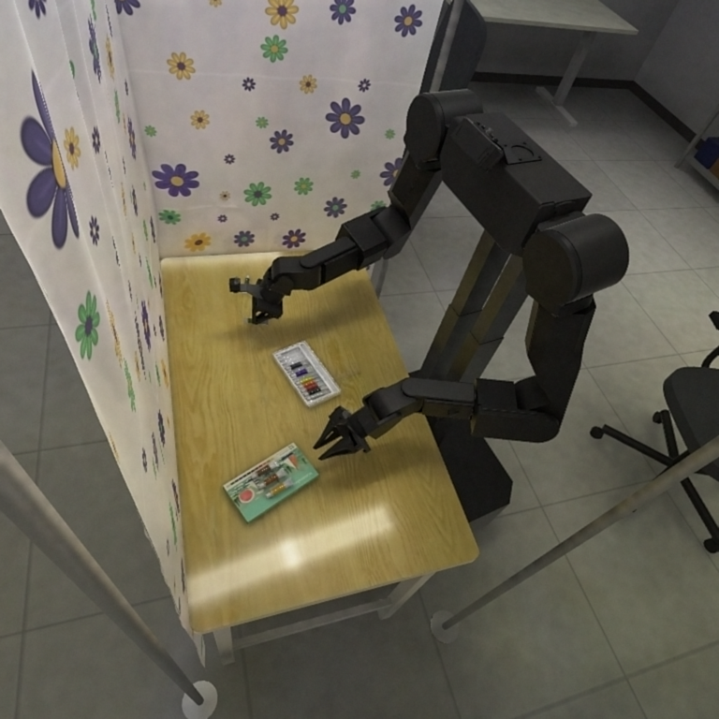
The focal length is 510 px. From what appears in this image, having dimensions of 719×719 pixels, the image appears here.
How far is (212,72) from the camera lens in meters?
1.12

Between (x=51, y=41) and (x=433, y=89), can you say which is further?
(x=433, y=89)

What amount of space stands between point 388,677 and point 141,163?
1.61m

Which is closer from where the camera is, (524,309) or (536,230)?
(536,230)

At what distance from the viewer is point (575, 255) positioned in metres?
0.74

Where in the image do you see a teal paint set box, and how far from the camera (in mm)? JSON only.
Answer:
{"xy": [240, 489], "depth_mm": 1085}

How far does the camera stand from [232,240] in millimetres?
1488

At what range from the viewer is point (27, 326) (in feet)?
7.00

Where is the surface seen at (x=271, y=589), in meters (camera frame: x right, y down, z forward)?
(-0.172, 0.447, 0.992)

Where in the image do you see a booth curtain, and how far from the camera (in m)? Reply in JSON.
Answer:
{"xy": [63, 101], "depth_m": 0.402}

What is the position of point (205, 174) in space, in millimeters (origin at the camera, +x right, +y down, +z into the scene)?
(-390, -468, 1292)

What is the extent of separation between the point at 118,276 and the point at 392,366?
89.9 centimetres

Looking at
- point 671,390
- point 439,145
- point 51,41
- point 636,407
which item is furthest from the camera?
point 636,407

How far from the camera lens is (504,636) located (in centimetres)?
171.2

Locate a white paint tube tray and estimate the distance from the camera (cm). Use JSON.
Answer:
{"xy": [280, 356], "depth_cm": 132.5}

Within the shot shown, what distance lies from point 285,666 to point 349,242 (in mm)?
1275

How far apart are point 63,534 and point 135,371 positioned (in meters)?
0.30

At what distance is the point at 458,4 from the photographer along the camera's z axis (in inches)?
46.37

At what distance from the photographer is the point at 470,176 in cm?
90.1

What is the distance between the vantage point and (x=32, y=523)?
318 millimetres
